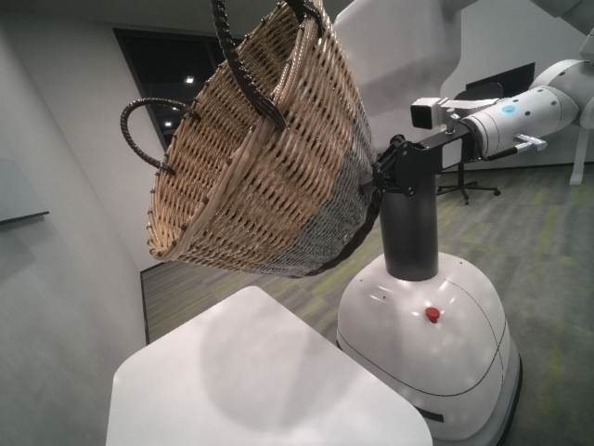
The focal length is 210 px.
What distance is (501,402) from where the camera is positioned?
2.112 feet

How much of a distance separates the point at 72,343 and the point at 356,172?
0.934 metres

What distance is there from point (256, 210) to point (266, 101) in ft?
0.345

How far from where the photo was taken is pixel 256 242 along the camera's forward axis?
0.262 meters

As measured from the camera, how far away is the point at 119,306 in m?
1.236

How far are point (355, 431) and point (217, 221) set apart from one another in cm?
34.8

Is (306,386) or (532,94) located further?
(306,386)

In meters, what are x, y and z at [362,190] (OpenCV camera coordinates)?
(0.095, -0.048, 0.311)

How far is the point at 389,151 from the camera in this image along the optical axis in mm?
289

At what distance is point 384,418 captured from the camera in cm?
30.7

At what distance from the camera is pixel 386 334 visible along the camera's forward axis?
0.639m

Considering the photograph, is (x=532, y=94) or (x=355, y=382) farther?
(x=355, y=382)

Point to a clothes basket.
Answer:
[299,200]

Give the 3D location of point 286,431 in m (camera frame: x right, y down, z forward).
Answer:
(-0.016, 0.313, 0.321)

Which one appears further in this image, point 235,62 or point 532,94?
point 532,94

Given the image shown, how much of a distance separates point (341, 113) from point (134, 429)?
0.617 meters

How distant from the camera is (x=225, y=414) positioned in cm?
36.4

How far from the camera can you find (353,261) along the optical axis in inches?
69.66
